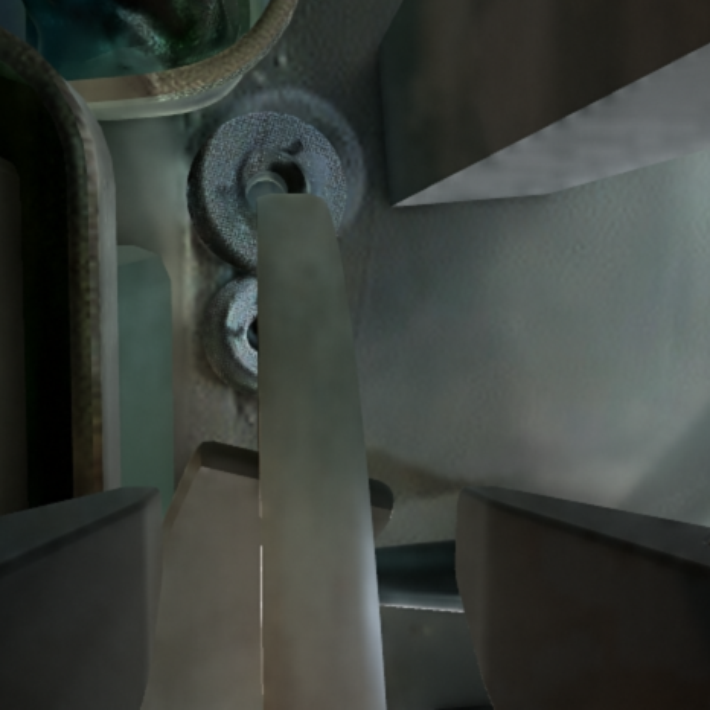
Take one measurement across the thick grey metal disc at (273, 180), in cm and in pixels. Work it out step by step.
Real span: about 13.0 cm
Edge pixels: (192, 221), (334, 150)
Span in the image = sqrt((334 - 192)^2 + (221 - 150)^2) = 159 px
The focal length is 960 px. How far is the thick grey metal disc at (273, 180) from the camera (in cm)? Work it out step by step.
Distance = focal length * real span / span in the image = 960 * 13.0 / 159 = 78.5 cm
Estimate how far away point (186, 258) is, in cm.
85.4
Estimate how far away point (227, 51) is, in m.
0.583
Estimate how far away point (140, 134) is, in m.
0.846
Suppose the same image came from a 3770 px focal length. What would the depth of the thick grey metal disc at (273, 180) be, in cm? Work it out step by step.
Distance = focal length * real span / span in the image = 3770 * 13.0 / 159 = 308.2 cm
